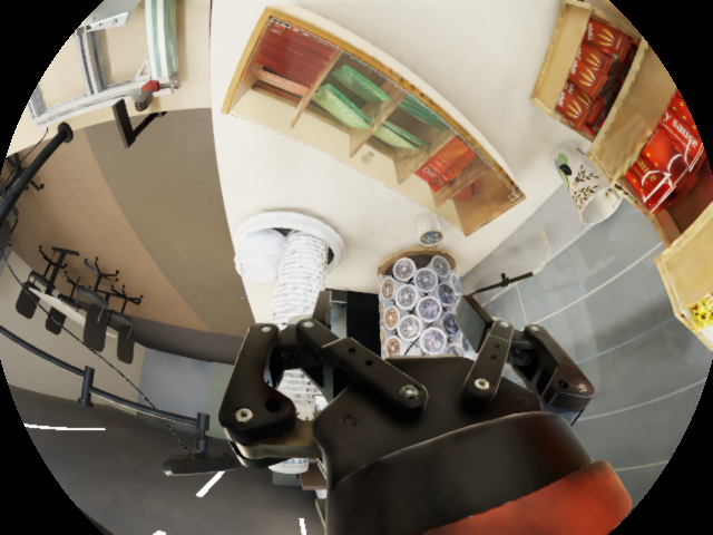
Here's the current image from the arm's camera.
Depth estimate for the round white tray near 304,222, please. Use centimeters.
~44.4 cm

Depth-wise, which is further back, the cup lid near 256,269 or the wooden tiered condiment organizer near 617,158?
the cup lid

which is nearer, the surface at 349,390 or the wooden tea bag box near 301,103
the surface at 349,390

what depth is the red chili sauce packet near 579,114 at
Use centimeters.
~17.9 cm

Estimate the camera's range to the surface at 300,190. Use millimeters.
~400 mm

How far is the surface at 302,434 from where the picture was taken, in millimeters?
~65 mm

